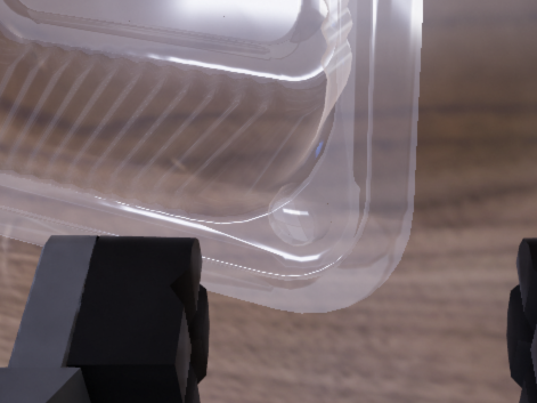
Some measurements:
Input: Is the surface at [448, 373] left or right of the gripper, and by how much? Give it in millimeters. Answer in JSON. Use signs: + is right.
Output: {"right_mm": 20}
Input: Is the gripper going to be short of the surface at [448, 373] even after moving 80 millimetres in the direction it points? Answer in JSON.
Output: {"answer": false}
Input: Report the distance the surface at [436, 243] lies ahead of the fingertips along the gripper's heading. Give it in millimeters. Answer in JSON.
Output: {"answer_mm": 60}
